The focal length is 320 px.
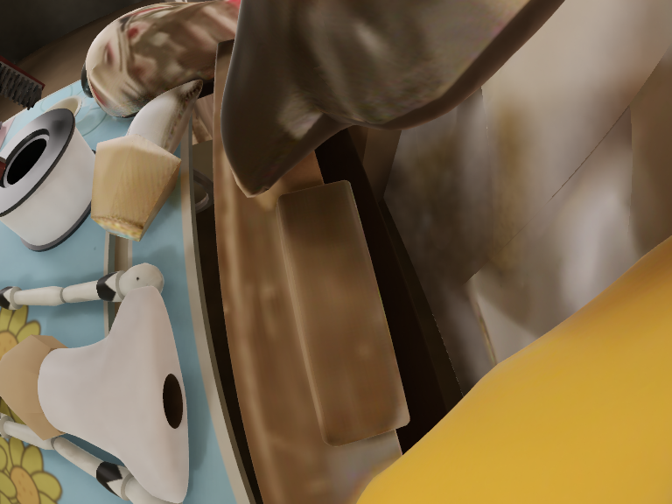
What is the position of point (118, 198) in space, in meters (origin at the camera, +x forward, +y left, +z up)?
(0.124, 0.101, 0.025)

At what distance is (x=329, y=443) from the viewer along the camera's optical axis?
0.223 ft

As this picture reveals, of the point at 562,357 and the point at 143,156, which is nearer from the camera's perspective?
the point at 562,357

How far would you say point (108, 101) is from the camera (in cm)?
17.2

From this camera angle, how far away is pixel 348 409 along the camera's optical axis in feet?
0.23

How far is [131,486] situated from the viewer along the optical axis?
3.49 inches

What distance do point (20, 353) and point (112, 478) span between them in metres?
0.07

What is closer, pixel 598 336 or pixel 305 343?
pixel 598 336

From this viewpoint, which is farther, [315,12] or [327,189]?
[327,189]

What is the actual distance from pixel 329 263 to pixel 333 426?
4.3 cm

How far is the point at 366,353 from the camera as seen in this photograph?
0.254 feet

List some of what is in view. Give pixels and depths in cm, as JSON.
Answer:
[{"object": "brown block", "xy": [310, 225], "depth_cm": 9.3}]

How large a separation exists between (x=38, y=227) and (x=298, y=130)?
17.6 cm

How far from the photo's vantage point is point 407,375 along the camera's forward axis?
136mm

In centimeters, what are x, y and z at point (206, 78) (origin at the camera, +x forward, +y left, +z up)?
(18.0, 8.7, 11.6)

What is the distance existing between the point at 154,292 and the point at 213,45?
6.14 inches

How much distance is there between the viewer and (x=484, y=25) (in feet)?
0.14

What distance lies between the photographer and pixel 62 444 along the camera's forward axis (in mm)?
94
